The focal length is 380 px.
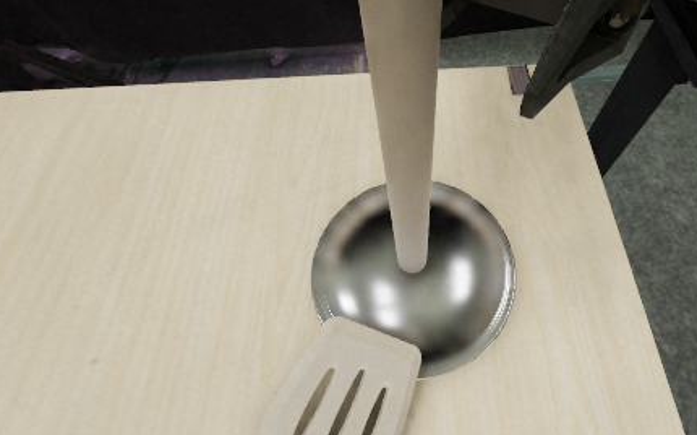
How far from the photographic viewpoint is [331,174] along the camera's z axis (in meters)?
0.331

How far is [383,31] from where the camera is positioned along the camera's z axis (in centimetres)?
8.7

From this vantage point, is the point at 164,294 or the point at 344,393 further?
the point at 164,294

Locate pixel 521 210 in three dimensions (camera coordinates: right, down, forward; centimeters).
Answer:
(13.8, -0.6, 28.5)

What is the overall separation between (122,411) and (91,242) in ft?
0.442

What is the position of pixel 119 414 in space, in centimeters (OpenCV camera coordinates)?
(-14.1, 12.4, 27.9)

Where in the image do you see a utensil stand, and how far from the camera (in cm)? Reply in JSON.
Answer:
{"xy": [453, 296], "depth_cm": 25.3}

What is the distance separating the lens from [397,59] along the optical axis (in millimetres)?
93

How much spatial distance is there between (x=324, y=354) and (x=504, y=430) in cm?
12.0

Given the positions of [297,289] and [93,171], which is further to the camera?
[93,171]

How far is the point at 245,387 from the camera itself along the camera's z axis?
10.66 inches

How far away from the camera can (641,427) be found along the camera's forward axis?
214mm

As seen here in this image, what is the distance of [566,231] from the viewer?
0.891ft

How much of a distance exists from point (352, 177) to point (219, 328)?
5.83 inches

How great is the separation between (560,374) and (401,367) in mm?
105

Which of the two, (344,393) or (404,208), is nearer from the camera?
(404,208)

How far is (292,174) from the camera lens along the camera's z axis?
13.30 inches

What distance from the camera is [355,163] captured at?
0.332 metres
